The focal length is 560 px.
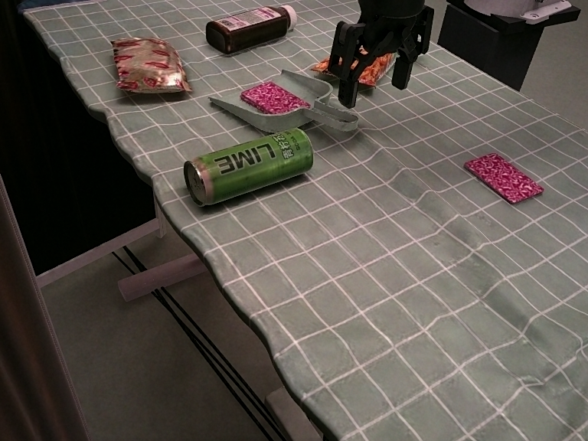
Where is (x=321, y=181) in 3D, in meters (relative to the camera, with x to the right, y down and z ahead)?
(0.033, -0.048, 0.687)

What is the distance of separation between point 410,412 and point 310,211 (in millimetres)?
257

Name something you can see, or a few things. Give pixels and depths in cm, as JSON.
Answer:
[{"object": "green drink can", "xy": [236, 161], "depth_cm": 61.6}, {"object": "dark brown bottle", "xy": [272, 27], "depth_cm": 93.5}, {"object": "pale green dustpan", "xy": [318, 87], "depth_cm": 81.7}]

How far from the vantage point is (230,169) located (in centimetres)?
61.1

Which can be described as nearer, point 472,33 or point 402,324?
point 402,324

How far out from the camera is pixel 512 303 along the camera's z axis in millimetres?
548

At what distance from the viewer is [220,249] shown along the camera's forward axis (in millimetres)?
583

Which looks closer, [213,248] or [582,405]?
[582,405]

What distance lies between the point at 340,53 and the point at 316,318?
0.974ft

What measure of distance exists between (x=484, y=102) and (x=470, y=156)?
6.06 inches

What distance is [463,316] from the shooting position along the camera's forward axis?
54.4 cm

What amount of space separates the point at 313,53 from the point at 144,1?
1.157ft

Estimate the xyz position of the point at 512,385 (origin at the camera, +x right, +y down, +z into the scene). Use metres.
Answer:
(0.190, 0.144, 0.490)

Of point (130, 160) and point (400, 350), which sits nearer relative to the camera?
point (400, 350)

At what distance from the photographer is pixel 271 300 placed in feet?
1.776

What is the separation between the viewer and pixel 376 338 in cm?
51.8

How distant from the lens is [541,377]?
1.641 feet

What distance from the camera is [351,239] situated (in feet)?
2.019
